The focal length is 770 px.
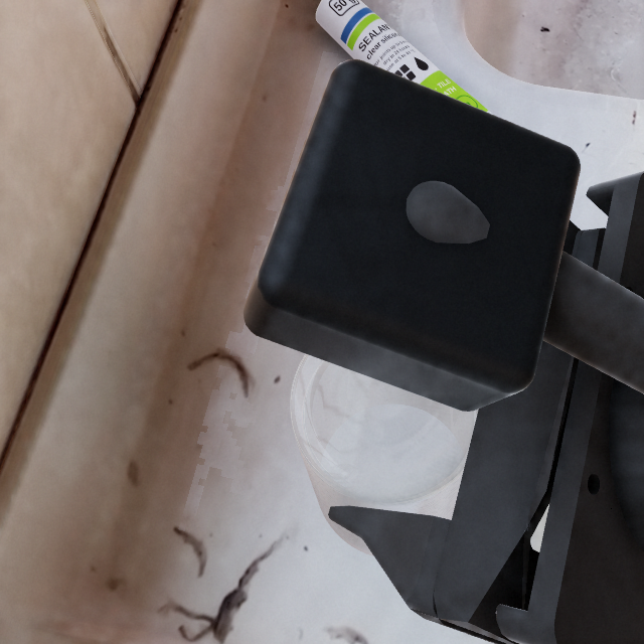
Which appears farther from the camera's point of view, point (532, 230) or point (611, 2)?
point (611, 2)

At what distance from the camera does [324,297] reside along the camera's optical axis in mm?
104

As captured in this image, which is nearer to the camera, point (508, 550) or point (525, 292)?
point (525, 292)

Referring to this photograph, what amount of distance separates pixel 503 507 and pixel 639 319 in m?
0.052

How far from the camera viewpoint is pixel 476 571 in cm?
15.3

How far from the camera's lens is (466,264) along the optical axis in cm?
10.9

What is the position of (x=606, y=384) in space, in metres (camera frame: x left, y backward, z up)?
(-0.055, -0.151, -0.012)

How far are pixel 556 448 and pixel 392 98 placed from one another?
0.076 meters

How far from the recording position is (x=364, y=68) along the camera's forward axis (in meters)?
0.115

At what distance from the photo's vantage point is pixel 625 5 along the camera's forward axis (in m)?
0.559

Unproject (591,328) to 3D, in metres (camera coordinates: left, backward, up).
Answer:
(-0.042, -0.120, -0.001)

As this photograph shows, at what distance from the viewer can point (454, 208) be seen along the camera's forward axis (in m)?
0.110

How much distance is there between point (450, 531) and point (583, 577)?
0.092 feet

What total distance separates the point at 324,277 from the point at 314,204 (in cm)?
1.1

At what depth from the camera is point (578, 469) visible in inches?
5.72

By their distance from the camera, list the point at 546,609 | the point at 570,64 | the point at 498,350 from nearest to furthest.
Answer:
the point at 498,350 → the point at 546,609 → the point at 570,64

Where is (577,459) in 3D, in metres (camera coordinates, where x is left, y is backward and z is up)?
(-0.048, -0.146, -0.026)

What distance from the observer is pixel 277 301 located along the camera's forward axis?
104 mm

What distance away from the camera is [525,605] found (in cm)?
16.5

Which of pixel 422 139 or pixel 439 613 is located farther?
pixel 439 613

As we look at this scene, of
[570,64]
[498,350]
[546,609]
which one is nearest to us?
[498,350]

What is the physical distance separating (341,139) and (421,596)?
0.096 meters

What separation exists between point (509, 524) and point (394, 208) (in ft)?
0.252
